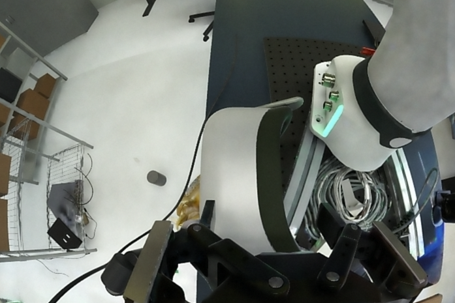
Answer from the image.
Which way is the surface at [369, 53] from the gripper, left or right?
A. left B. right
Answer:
B
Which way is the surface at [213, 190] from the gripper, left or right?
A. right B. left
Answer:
B
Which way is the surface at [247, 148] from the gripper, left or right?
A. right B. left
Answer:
B
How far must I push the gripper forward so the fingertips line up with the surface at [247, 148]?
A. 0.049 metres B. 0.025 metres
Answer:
A
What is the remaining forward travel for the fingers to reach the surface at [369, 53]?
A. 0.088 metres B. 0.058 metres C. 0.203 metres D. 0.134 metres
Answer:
A
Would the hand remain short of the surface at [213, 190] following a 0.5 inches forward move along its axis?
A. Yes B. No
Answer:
A
